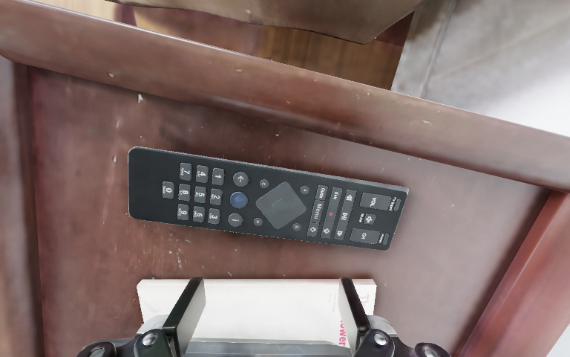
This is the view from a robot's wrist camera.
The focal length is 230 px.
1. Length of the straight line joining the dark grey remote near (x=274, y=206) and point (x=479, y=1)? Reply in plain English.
A straight line from the dark grey remote near (x=274, y=206) to point (x=479, y=1) would be 0.629 m long.
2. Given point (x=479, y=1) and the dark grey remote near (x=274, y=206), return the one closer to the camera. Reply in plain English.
Point (x=479, y=1) and the dark grey remote near (x=274, y=206) differ in depth, and the closer of them is the dark grey remote near (x=274, y=206).
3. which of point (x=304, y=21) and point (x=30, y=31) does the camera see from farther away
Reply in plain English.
Ranking point (x=304, y=21) and point (x=30, y=31) by depth, the farther comes out as point (x=304, y=21).
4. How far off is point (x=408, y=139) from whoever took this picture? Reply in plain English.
The range from the camera to point (x=408, y=139) is 0.134 m.
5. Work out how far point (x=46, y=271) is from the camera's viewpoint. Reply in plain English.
Looking through the camera, point (x=46, y=271) is about 0.182 m away.
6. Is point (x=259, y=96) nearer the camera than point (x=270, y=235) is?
Yes.
